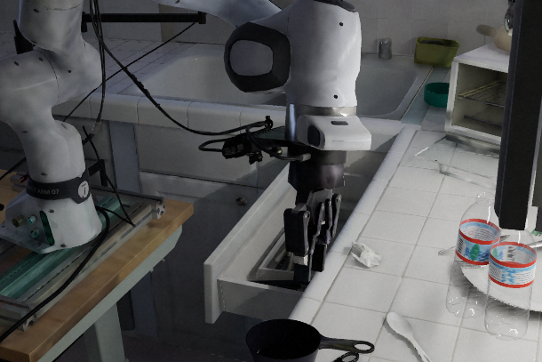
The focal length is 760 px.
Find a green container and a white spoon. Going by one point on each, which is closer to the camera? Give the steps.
Green container: at (425, 52), depth ≈ 230.1 cm
White spoon: at (398, 326), depth ≈ 115.2 cm
Depths: 115.2 < 230.1
Closer: white spoon
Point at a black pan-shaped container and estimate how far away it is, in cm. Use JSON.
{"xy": [273, 342], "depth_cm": 104.2}
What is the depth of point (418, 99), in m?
2.064
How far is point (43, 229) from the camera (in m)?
1.515
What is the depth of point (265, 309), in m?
1.493
